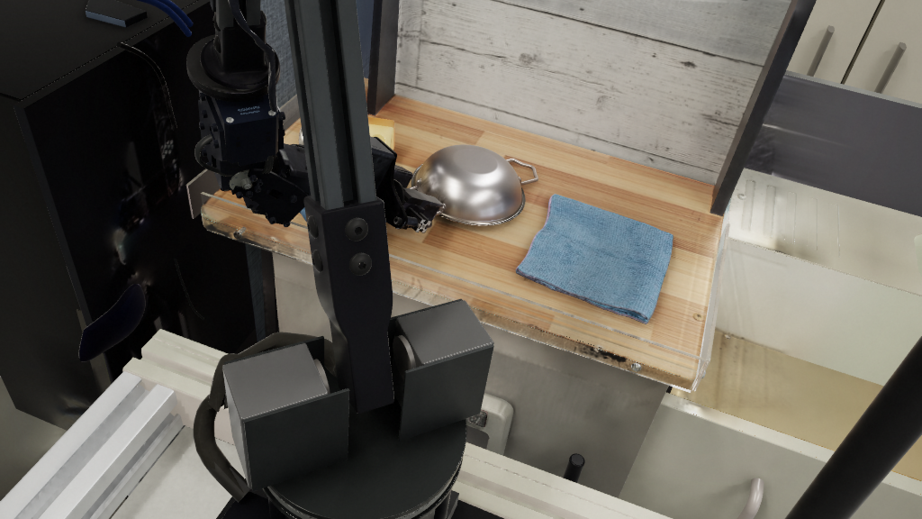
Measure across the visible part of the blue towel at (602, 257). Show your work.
Actual size ≈ 10.2 cm
Edge pixels: (537, 233), (663, 281)
Size in pixels = √((663 − 537)² + (281 − 233)²) = 135 px
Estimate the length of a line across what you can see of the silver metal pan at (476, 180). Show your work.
Actual size ≈ 9.4 cm
Edge pixels: (417, 167), (524, 203)
Size in pixels = √((524 − 417)² + (203 − 167)²) = 113 px
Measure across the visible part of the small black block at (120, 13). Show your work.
Actual size ≈ 5.6 cm
Edge pixels: (87, 5), (142, 19)
Size in pixels = √((142 − 87)² + (19 − 5)²) = 57 px
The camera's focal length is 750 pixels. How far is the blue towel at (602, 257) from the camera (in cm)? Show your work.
Distance = focal length × actual size / size in pixels = 750 × 10.2 / 135 = 56.7 cm
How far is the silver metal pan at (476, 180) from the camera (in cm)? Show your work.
Distance = focal length × actual size / size in pixels = 750 × 9.4 / 113 = 62.4 cm
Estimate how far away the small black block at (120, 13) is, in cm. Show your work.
Distance = focal length × actual size / size in pixels = 750 × 5.6 / 57 = 73.7 cm
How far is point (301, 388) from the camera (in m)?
0.290
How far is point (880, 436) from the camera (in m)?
0.194
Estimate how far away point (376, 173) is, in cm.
52.1
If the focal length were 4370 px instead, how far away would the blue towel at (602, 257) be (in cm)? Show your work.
Distance = focal length × actual size / size in pixels = 4370 × 10.2 / 135 = 330.2 cm
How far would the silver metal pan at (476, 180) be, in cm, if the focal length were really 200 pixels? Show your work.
Distance = focal length × actual size / size in pixels = 200 × 9.4 / 113 = 16.6 cm
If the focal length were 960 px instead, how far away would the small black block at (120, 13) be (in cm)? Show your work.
Distance = focal length × actual size / size in pixels = 960 × 5.6 / 57 = 94.3 cm
